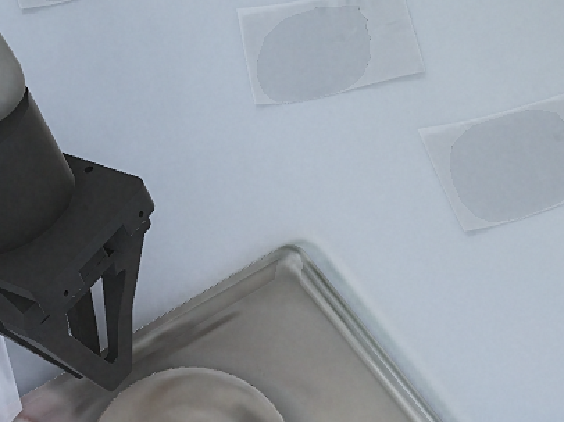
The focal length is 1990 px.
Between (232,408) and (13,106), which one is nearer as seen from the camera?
(13,106)

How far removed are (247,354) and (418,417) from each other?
8.1cm

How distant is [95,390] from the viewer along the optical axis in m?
0.880

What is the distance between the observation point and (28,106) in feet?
2.465

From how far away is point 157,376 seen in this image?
868 mm

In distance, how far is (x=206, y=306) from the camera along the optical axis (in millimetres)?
900

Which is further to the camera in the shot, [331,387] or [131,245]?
[331,387]

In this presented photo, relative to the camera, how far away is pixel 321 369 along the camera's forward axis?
35.27 inches

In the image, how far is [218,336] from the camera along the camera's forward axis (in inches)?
35.40

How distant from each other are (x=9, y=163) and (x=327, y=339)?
0.705 feet

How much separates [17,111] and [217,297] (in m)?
0.184

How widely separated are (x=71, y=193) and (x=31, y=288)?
0.163ft

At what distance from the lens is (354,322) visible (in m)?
0.902

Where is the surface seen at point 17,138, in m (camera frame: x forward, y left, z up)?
(0.744, 0.099, 0.027)

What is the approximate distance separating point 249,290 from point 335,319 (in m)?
0.042

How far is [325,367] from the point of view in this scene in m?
0.897

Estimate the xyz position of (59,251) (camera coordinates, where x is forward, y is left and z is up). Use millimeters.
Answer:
(755, 85, -16)

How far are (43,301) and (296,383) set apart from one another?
180mm

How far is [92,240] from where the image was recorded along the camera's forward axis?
754 millimetres

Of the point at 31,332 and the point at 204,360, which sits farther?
the point at 204,360

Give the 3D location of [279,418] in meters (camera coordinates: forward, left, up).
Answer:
(0.863, 0.001, -0.090)
